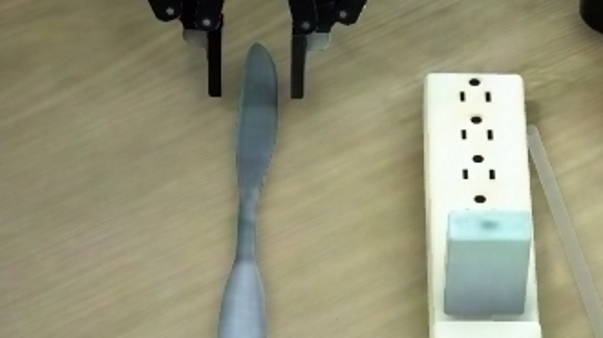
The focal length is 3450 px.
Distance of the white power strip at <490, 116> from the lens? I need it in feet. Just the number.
5.5
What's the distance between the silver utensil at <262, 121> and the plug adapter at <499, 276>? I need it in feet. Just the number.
0.7
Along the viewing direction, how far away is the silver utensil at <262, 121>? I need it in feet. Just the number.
5.6
